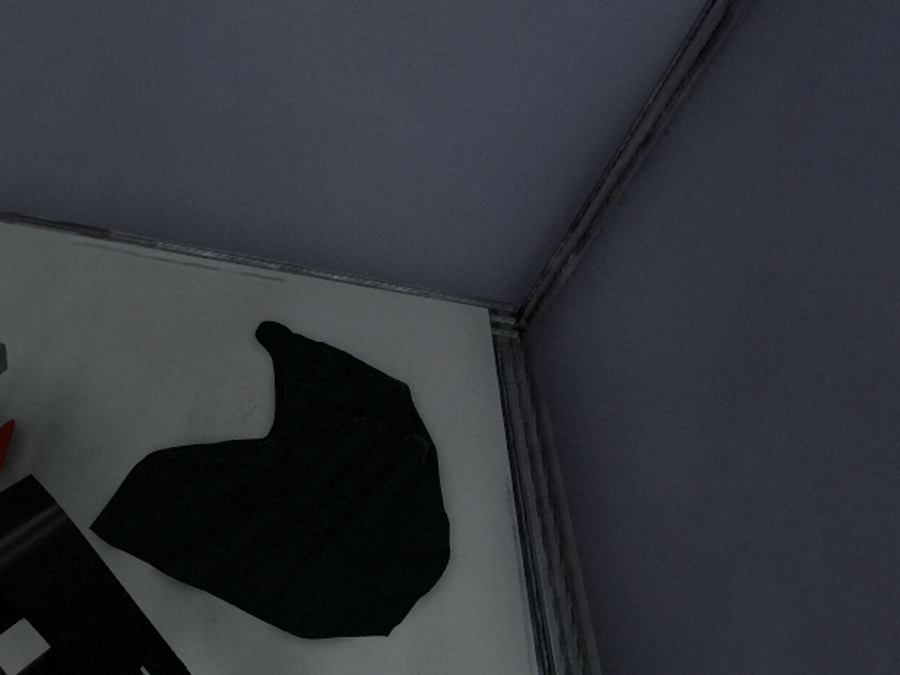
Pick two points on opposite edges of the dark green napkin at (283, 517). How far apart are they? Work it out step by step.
Actual size ≈ 33.9 cm
Opposite edges: (236, 607), (365, 363)
Apparent size = √((365 − 236)² + (607 − 363)²) = 276 px
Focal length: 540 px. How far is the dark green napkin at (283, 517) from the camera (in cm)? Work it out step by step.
Distance = focal length × actual size / apparent size = 540 × 33.9 / 276 = 66.3 cm
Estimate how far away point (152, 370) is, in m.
0.666
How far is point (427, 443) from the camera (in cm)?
67.2
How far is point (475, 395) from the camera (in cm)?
76.1
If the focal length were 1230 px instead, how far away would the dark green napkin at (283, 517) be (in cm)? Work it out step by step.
Distance = focal length × actual size / apparent size = 1230 × 33.9 / 276 = 151.1 cm
